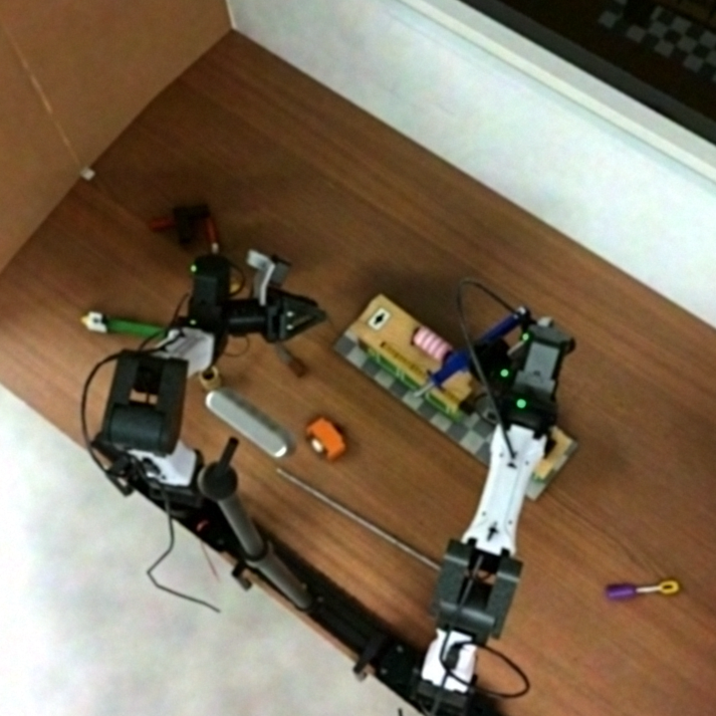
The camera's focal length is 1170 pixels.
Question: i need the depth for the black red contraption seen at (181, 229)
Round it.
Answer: 2.1 meters

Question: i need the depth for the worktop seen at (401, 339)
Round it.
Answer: 1.9 meters

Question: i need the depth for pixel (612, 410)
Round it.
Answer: 2.0 meters

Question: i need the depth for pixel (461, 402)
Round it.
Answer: 1.8 meters

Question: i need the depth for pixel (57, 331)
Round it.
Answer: 2.0 meters

